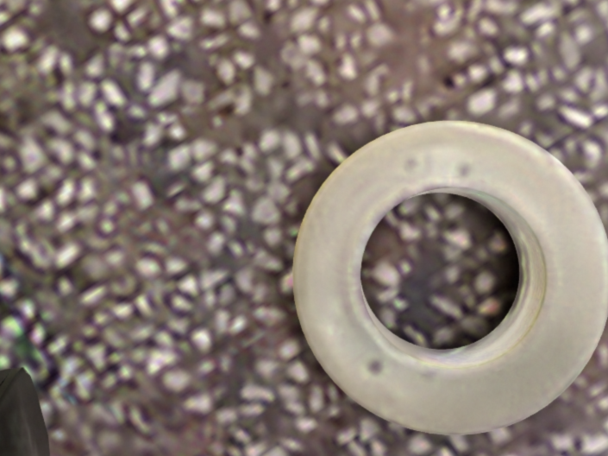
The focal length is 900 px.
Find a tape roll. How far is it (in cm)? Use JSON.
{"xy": [501, 175], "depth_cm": 11.8}
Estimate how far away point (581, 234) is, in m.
0.118
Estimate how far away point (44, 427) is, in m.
0.102
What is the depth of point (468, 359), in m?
0.124
